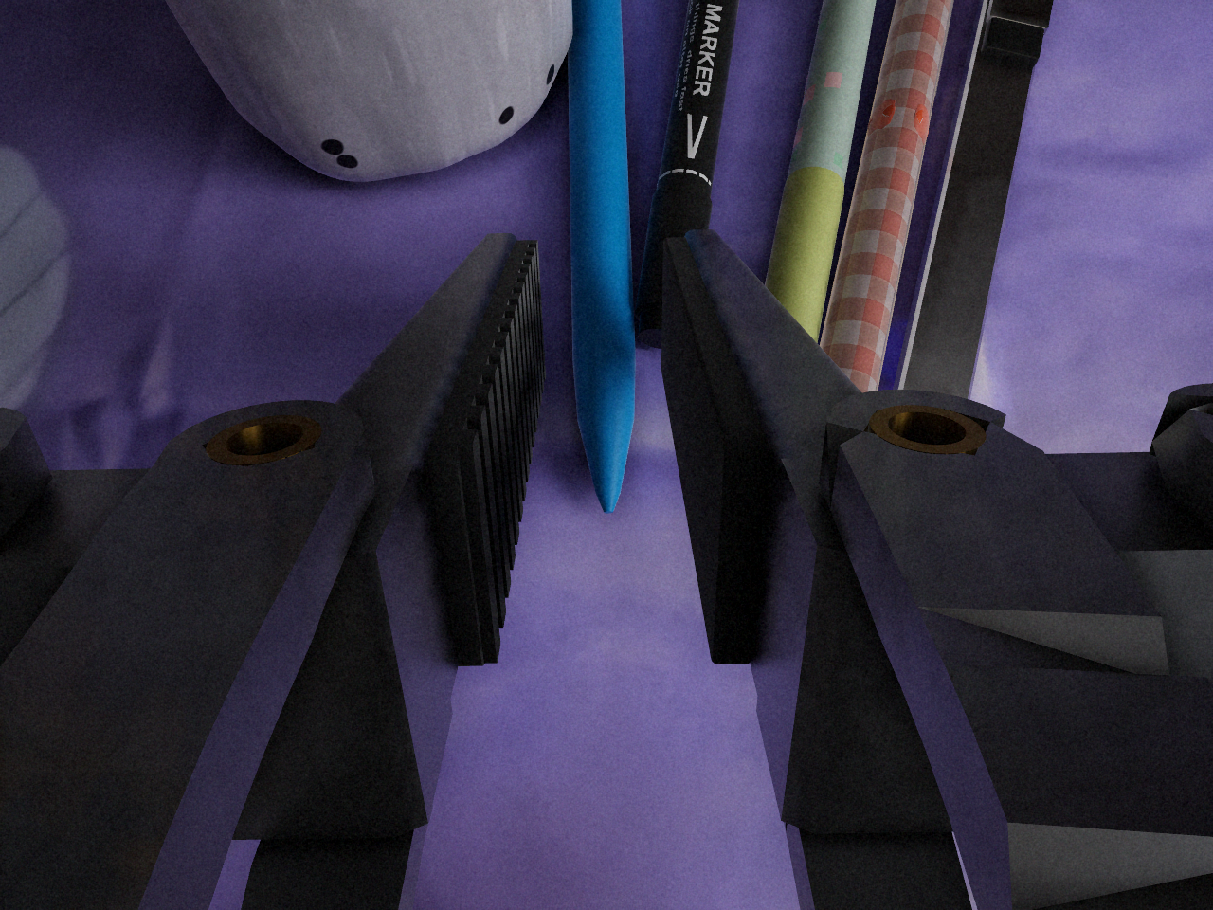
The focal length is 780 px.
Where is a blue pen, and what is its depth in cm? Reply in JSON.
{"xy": [608, 439], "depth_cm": 11.8}
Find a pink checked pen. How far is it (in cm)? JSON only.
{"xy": [875, 256], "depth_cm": 12.5}
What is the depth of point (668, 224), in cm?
12.7
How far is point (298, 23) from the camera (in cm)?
10.3
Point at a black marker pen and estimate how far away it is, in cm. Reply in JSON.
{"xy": [713, 27], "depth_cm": 13.8}
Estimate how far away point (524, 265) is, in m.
0.10
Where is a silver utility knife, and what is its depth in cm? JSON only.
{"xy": [964, 278], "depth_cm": 12.9}
